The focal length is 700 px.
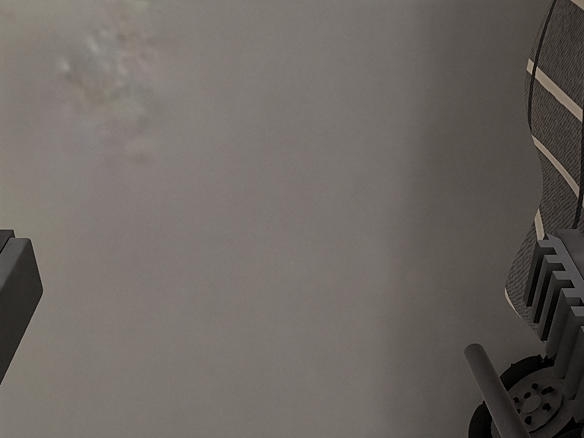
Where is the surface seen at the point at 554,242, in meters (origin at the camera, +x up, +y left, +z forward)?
(-0.004, -0.041, 0.109)

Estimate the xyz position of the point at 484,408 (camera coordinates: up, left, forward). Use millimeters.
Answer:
(-213, -216, 784)

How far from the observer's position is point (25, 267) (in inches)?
4.29

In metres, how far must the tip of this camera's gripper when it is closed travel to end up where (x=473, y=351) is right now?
0.569

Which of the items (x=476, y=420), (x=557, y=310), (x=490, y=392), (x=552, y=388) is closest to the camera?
(x=557, y=310)

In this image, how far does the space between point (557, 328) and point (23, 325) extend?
0.080 meters

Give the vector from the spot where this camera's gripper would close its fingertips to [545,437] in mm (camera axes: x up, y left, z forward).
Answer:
(-206, -248, 567)

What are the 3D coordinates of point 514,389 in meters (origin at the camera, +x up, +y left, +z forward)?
(-0.189, -0.247, 0.775)

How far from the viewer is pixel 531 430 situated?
699 mm

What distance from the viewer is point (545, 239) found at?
0.360ft

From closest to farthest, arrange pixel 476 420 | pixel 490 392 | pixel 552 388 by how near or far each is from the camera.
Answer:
1. pixel 490 392
2. pixel 552 388
3. pixel 476 420

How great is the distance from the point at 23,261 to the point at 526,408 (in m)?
0.708

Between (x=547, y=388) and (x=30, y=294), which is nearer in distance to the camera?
(x=30, y=294)

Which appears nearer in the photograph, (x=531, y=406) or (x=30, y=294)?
(x=30, y=294)

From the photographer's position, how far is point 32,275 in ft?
0.367

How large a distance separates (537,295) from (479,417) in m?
0.716

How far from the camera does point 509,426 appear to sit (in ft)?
1.730

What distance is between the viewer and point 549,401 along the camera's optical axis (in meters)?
0.713

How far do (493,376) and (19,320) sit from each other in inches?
21.58

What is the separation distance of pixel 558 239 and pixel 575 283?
1.1cm

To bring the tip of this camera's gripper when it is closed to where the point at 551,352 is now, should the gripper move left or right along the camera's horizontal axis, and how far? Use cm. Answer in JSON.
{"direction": "right", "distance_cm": 4.0}

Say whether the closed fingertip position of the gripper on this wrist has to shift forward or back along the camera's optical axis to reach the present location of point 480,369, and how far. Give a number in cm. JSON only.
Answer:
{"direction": "forward", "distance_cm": 49.9}

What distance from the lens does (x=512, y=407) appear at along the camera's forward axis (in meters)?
0.550

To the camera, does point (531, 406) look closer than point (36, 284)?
No

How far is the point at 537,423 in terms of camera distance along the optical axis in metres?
0.701

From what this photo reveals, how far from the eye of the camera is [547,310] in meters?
0.105
